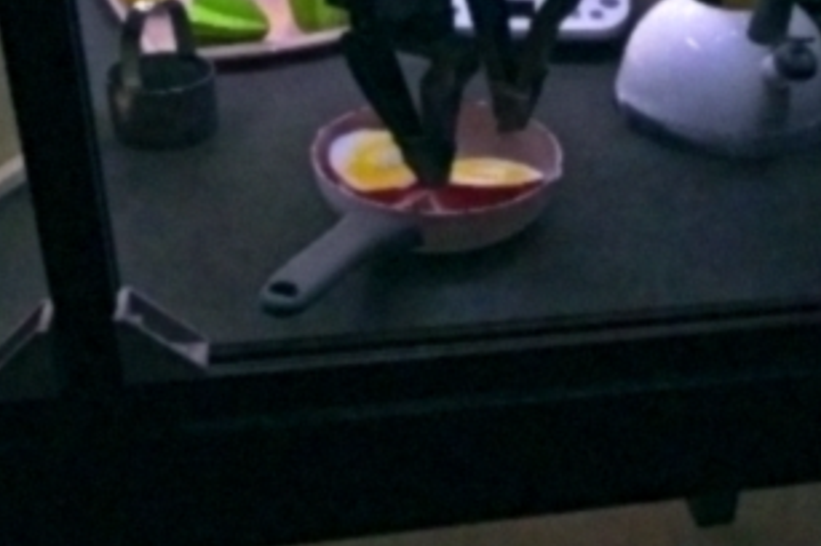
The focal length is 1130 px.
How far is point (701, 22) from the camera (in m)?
0.610
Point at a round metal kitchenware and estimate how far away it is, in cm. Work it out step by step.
Pixel: (169, 105)
Edges: (104, 81), (213, 65)
Size in the image = √((213 − 104)² + (81 − 65)²) = 110 px
Real size ≈ 5.7 cm
Depth = focal length × real size ÷ size in the image = 1130 × 5.7 ÷ 110 = 58.6 cm
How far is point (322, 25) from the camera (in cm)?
72.9
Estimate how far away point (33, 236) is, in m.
0.511
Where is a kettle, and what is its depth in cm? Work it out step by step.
Pixel: (734, 38)
Edges: (634, 30), (817, 30)
Size in the image = 817 − 634 = 183 px
Real size ≈ 10.1 cm
Depth = focal length × real size ÷ size in the image = 1130 × 10.1 ÷ 183 = 62.4 cm
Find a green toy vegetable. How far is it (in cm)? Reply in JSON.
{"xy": [220, 22], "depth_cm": 67.8}
